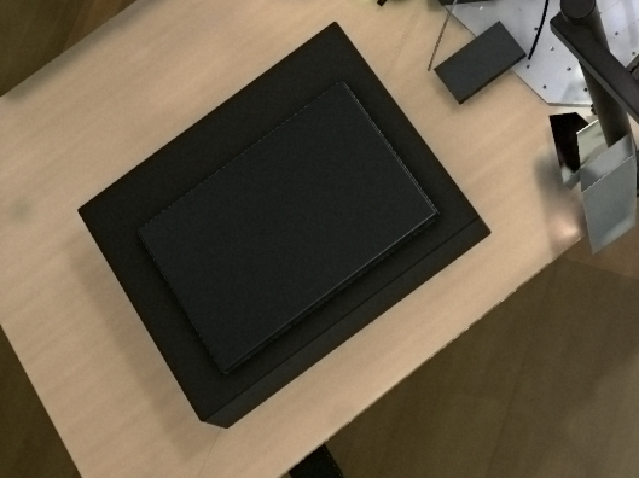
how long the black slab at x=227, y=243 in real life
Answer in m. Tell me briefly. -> Around 0.34 m long.
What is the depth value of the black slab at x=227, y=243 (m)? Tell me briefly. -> 1.73 m or so.
